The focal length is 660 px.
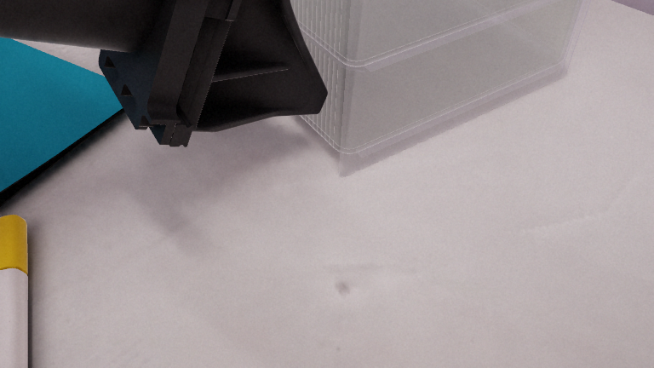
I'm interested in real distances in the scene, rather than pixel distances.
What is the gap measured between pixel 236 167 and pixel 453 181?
0.346ft

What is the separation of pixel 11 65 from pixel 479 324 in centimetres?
28.4

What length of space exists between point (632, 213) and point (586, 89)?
100mm

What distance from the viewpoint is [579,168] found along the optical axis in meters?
0.331

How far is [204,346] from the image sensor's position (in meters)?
0.249

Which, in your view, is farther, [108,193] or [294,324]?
[108,193]

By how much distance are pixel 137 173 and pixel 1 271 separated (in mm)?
80

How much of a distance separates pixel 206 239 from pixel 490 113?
171 millimetres

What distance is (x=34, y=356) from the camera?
24.3cm

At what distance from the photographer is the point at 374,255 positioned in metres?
0.284

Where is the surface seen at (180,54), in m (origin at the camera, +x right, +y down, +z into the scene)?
(-0.047, -0.041, 0.211)

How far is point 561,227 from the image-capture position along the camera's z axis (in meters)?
0.301

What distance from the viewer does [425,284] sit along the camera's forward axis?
0.899 feet

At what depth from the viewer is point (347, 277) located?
0.275 meters

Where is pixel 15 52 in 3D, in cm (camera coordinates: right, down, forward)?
(-17.7, -7.5, 37.6)

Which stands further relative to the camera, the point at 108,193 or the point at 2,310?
the point at 108,193

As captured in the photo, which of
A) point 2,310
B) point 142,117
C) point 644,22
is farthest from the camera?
point 644,22

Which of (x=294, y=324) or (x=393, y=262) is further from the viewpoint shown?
(x=393, y=262)

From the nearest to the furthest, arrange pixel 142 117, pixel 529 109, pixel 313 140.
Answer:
pixel 142 117 < pixel 313 140 < pixel 529 109

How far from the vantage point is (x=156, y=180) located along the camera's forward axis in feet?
1.026

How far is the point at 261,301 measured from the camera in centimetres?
26.5

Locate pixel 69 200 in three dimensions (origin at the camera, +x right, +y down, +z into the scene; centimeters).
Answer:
(-11.7, 0.8, 30.1)

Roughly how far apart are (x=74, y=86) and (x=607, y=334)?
285 mm
